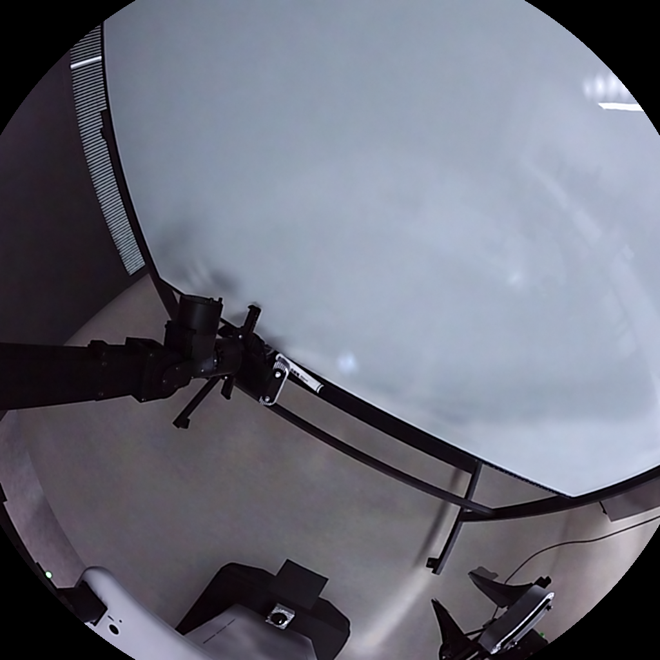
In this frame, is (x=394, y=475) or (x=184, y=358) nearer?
(x=184, y=358)

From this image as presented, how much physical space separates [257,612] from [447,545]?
73.4 cm

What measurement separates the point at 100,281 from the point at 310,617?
6.879 ft

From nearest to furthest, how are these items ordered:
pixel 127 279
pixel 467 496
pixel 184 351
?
pixel 184 351 < pixel 467 496 < pixel 127 279

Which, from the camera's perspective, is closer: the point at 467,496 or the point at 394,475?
the point at 394,475

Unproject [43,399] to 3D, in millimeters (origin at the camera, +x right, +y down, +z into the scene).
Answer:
(-223, 54, 112)

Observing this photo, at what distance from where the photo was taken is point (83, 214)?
0.961 m

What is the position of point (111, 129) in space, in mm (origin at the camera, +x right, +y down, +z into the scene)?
(-441, -405, 286)

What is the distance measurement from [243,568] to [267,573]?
3.48 inches

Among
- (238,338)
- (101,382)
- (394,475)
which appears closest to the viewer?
(101,382)

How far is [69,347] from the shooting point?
154 mm

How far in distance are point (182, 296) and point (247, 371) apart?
0.149 metres

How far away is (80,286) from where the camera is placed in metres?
1.147

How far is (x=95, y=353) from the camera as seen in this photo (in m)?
0.174

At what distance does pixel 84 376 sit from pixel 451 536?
117.6cm

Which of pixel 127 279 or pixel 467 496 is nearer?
pixel 467 496

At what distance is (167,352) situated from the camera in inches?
10.06

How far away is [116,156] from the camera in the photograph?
0.339 m

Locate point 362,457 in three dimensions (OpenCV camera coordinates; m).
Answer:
(0.097, 0.380, 0.723)

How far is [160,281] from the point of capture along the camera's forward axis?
624 mm

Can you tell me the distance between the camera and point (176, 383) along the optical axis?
276mm

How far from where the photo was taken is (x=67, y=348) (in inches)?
5.92

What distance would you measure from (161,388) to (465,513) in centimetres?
108.8
